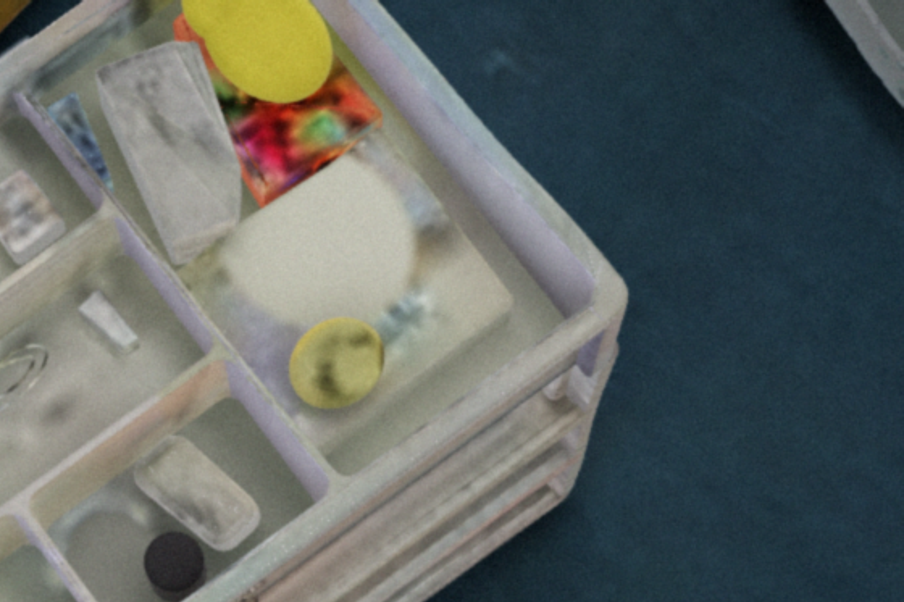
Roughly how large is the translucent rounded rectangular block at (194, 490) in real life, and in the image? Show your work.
Actual span ≈ 3.2 cm
Edges: (150, 451), (245, 537)
Span in pixels = sqrt((245 - 150)^2 + (537 - 451)^2) = 128 px
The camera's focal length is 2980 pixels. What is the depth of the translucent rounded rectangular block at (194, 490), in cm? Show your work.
Depth = focal length * actual span / span in pixels = 2980 * 3.2 / 128 = 74.5 cm
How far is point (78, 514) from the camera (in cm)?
76.2
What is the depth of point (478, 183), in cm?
75.8
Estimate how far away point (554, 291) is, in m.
0.762
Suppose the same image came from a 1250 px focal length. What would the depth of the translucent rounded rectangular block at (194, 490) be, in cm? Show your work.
Depth = focal length * actual span / span in pixels = 1250 * 3.2 / 128 = 31.2 cm
